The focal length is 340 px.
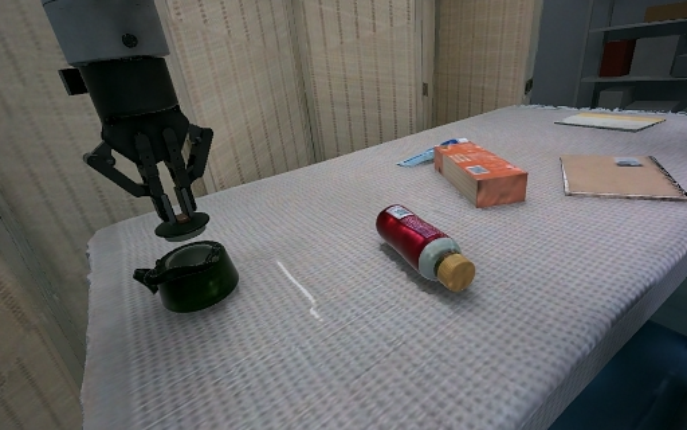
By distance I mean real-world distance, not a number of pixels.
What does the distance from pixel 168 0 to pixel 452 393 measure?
858 millimetres

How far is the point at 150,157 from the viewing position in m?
0.352

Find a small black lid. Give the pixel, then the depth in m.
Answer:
(200, 219), 0.401 m

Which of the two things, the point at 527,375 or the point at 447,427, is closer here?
the point at 447,427

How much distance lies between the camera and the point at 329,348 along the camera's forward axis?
0.339 metres

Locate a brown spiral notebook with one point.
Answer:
[635, 169]

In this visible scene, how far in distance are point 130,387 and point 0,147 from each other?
0.662 meters

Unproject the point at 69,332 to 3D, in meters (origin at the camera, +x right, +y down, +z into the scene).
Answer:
(-0.674, 0.288, 0.828)

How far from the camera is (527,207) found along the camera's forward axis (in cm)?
55.6

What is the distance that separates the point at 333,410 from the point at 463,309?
0.568 feet

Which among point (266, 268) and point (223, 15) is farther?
point (223, 15)

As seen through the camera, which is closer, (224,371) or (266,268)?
(224,371)

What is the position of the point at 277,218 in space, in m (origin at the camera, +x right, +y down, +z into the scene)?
(-0.126, 0.006, 0.640)

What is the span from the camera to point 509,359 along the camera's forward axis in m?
0.303

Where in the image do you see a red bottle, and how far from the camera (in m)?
(417, 253), 0.397 m

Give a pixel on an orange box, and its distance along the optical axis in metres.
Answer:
(501, 183), 0.557 metres

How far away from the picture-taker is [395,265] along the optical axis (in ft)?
1.493

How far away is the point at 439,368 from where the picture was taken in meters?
0.303

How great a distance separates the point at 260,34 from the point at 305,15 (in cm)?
18.3

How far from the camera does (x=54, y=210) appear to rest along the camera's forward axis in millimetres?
738

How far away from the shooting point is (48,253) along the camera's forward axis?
0.761m
